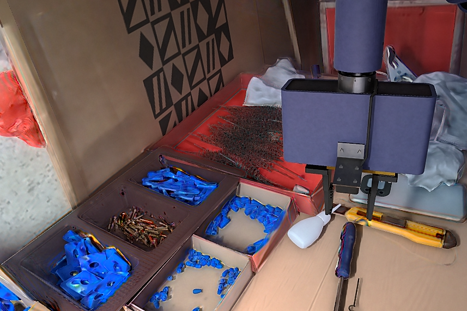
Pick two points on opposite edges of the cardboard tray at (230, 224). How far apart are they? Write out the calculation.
True size ~ 10.6 cm
Opposite edges: (229, 248), (270, 189)
Size in pixels = sqrt((270 - 229)**2 + (248 - 189)**2) = 72 px
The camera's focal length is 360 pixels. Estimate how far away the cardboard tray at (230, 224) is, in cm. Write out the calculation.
Distance = focal length * true size / size in pixels = 360 * 10.6 / 72 = 53.0 cm
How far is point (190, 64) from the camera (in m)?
0.733
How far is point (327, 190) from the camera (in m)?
0.421
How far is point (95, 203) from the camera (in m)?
0.556
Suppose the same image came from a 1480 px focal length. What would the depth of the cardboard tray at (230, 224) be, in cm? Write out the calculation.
Distance = focal length * true size / size in pixels = 1480 * 10.6 / 72 = 217.9 cm
